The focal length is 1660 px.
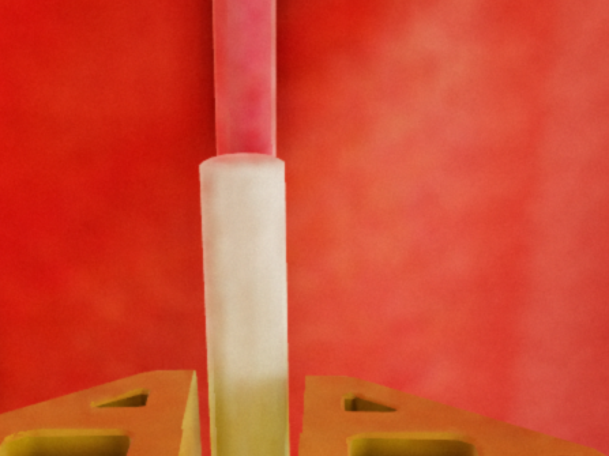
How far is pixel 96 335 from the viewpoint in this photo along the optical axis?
0.720ft

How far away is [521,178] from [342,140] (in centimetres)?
2.3

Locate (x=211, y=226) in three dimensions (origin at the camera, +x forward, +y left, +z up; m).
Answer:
(0.153, 0.009, 0.000)

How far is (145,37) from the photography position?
193 mm

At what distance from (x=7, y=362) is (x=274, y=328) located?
0.074m

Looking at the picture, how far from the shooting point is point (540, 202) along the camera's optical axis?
0.683ft

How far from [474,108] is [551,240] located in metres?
0.023

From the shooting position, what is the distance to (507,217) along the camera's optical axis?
210 mm

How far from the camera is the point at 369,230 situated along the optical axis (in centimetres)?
21.0

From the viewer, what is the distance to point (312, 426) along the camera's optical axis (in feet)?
0.465

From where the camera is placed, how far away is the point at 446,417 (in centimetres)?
14.5

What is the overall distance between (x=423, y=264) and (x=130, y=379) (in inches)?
2.62

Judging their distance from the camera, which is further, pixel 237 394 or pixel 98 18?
pixel 98 18

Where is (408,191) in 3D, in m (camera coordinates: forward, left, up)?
(0.207, -0.013, 0.005)

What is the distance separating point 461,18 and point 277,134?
27 mm

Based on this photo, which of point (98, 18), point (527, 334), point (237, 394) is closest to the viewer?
point (237, 394)

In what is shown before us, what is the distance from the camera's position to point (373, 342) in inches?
8.71

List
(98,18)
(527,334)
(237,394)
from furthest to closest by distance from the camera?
(527,334) → (98,18) → (237,394)

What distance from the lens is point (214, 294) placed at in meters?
0.156

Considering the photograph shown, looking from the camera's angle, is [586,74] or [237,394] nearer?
[237,394]

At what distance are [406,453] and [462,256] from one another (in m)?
0.075

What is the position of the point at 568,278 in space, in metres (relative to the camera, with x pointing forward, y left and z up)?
(0.216, -0.034, -0.007)

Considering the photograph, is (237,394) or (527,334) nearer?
(237,394)
